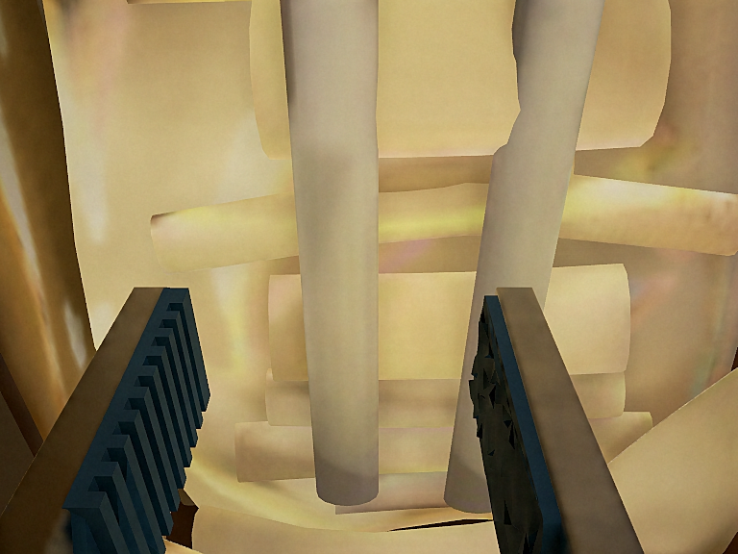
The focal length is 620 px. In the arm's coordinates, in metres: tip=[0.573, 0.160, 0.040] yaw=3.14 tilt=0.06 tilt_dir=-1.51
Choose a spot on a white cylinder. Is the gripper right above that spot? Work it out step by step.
White cylinder: at (338, 340)
Where the gripper would land: (341, 271)
Gap right in the picture ≈ -0.001 m
Gap up in the picture ≈ -0.017 m
Picture right, in the arm's axes = (cos(yaw), sin(yaw)) = (cos(3.14), sin(3.14)) = (-1.000, 0.002)
Picture up, in the arm's axes = (-sin(yaw), cos(yaw)) = (-0.002, -1.000)
Move = gap right × picture right + gap up × picture up = -0.001 × (-1.000, 0.002) + (-0.017) × (-0.002, -1.000) = (0.001, 0.017) m
Target = tip + move = (0.573, 0.160) + (0.001, 0.017) = (0.574, 0.177) m
Distance to move = √(0.001² + 0.017²) = 0.017 m
Lined up (within 0.02 m)? 0.017 < 0.02, so yes
